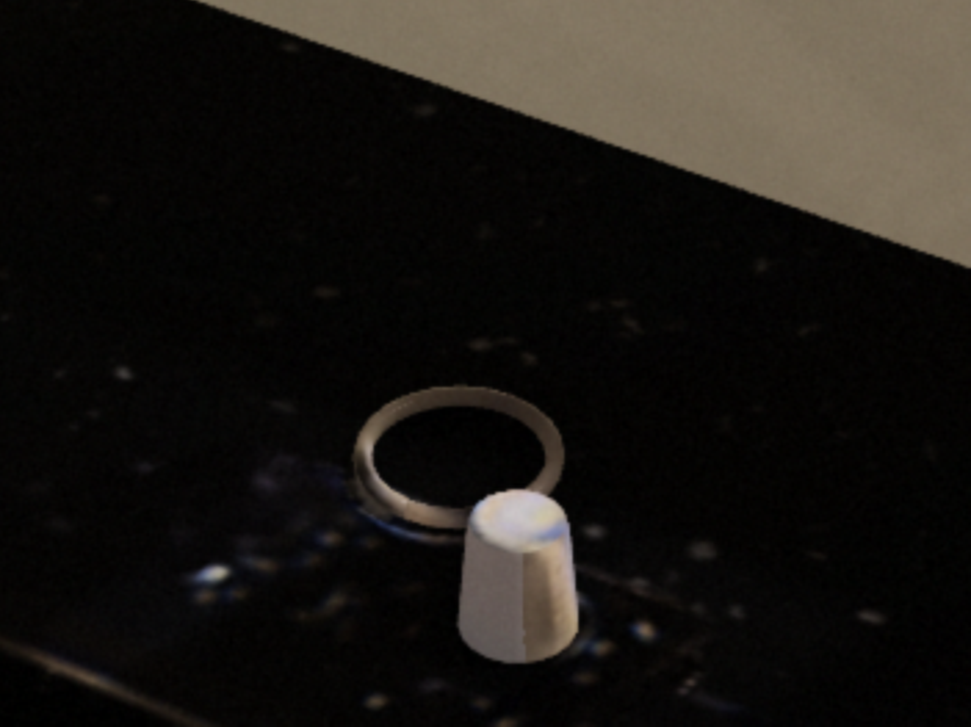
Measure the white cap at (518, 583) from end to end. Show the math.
Real size ≈ 2.2 cm
Edge pixels: (518, 489), (518, 663)
Apparent size = 663 - 489 = 174 px
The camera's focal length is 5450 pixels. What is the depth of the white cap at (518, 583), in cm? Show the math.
Distance = focal length * real size / apparent size = 5450 * 2.2 / 174 = 68.9 cm
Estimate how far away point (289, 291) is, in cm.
74.9
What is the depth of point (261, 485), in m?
0.716
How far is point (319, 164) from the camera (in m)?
0.772
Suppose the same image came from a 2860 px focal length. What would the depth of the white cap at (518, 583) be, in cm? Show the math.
Distance = focal length * real size / apparent size = 2860 * 2.2 / 174 = 36.2 cm
